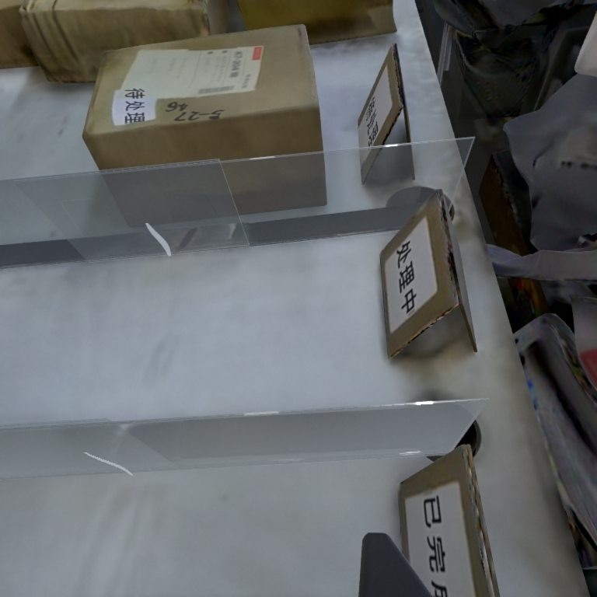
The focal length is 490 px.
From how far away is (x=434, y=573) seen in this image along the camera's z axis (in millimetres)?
275

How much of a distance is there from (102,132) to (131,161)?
34mm

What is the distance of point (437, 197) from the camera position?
0.376 metres

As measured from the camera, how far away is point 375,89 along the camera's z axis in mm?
513

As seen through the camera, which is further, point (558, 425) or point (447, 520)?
point (558, 425)

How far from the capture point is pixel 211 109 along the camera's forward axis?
0.422 m

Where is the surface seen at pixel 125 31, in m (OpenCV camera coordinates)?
(-0.211, -0.326, 0.597)

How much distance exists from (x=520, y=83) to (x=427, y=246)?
1.876 ft

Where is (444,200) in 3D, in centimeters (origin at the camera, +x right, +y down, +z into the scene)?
(11.2, -7.5, 37.5)

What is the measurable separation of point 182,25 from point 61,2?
0.478ft

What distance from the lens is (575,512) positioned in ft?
1.108

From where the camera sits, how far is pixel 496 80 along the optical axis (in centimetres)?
77.9

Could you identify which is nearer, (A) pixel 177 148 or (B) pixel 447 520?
(B) pixel 447 520

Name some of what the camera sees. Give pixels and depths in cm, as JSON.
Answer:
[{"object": "clear plastic divider", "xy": [22, 459], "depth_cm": 31.6}, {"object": "processing label card", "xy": [413, 264], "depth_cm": 38.7}, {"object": "pending label card", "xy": [387, 89], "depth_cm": 47.6}]

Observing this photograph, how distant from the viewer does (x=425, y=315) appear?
0.354 m

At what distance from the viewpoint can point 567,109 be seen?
53.3 centimetres

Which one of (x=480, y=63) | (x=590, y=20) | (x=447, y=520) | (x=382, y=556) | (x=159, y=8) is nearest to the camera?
(x=382, y=556)

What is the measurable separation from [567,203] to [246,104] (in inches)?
13.54
